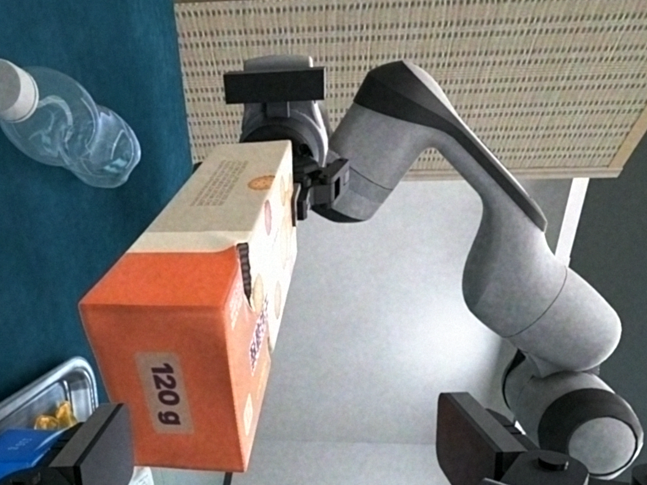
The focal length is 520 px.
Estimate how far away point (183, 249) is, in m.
0.222
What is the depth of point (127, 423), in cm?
14.2
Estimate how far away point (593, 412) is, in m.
0.554
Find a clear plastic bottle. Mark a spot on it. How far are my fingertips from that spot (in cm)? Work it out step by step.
Where the fingertips would meet: pixel (283, 420), depth ~ 15.1 cm
Clear plastic bottle: pixel (81, 137), depth ~ 34.7 cm
Forward = object depth - fingertip depth = 34.7 - 15.1 = 19.6 cm
Right of the fingertips ~ -13.1 cm
Down from the fingertips ~ -15.2 cm
Straight-line distance = sqrt(forward**2 + right**2 + down**2) = sqrt(19.6**2 + (-13.1)**2 + (-15.2)**2) = 28.1 cm
